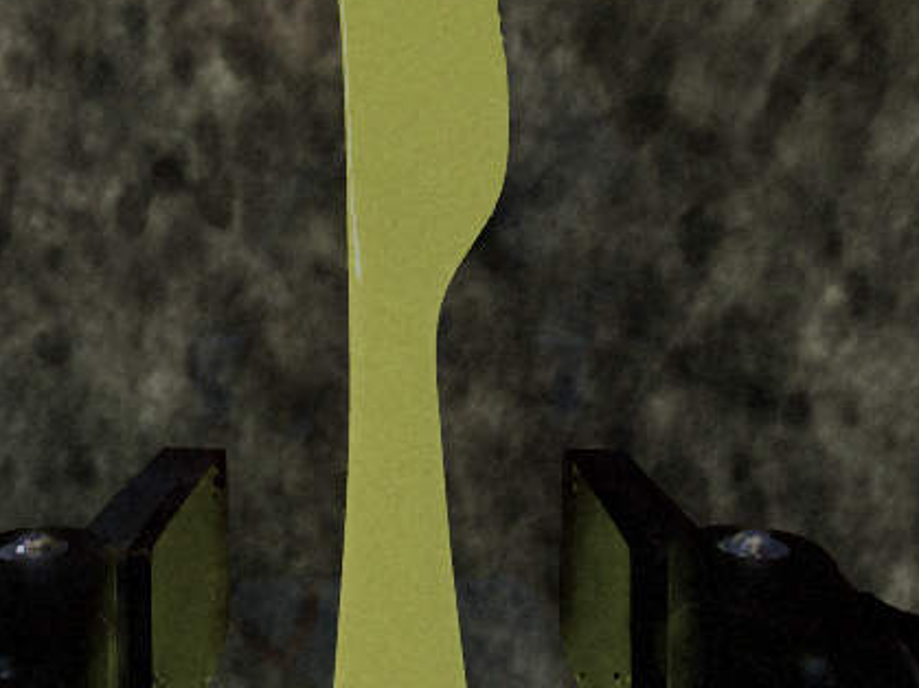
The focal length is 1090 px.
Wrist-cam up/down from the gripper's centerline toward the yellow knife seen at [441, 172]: Up
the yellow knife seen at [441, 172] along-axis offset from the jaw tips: 2.3cm
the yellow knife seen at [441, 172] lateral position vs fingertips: 0.6cm right
